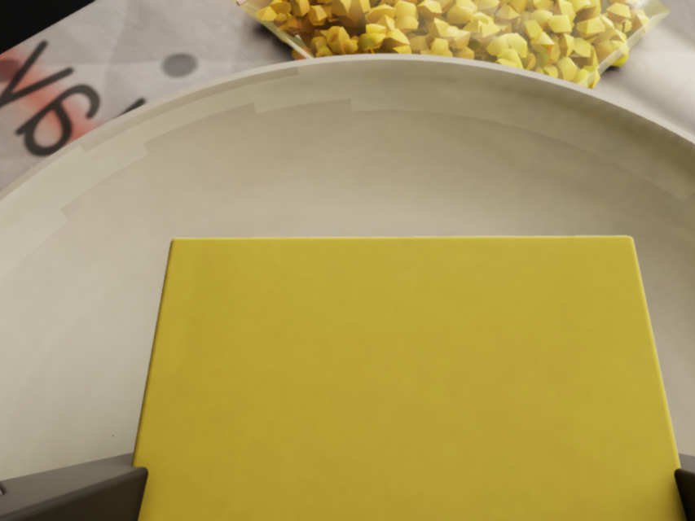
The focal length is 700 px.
What's the 3D distance the spot at pixel column 120, row 476 to the spot at pixel column 170, row 470?
0.006 m
Estimate how far from the lens the spot at pixel column 120, row 476 is.
0.070 m
What's the distance to the spot at pixel column 388, row 444 from the camera position?
0.075 m
Which one is farther, camera-wise: the spot at pixel column 257, row 180 or the spot at pixel column 170, row 470?
the spot at pixel column 257, row 180
